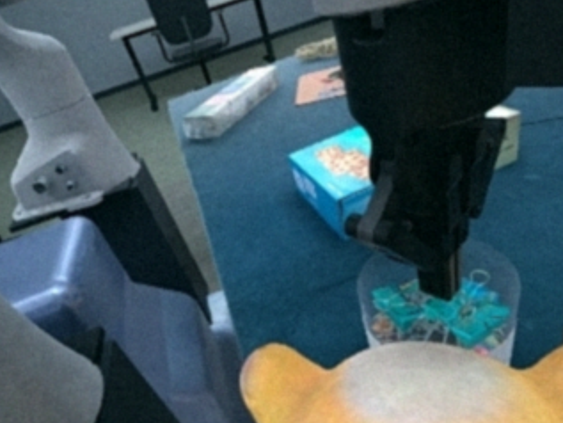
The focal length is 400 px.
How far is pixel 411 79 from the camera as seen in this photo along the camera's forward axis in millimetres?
158

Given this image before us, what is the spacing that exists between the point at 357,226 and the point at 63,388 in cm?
25.9

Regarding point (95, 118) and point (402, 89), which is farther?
point (95, 118)

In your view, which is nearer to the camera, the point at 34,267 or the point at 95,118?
the point at 34,267

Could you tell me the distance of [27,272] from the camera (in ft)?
1.587

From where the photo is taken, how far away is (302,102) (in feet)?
2.695

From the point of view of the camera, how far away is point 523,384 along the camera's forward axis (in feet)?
0.483

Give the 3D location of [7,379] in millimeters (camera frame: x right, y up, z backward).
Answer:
(-180, -112, -261)

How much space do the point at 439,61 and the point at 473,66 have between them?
0.013 m

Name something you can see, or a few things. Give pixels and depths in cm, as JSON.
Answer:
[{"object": "teal binder clip", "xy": [393, 303], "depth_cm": 26.0}]

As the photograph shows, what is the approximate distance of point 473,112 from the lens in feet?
0.531

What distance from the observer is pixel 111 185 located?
69.2 centimetres

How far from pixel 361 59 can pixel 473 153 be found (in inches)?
3.09

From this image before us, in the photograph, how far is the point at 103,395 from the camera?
329 mm

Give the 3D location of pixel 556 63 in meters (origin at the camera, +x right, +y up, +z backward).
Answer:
(0.075, 0.039, -0.112)

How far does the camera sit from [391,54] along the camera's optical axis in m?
0.156

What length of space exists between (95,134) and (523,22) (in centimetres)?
67.4
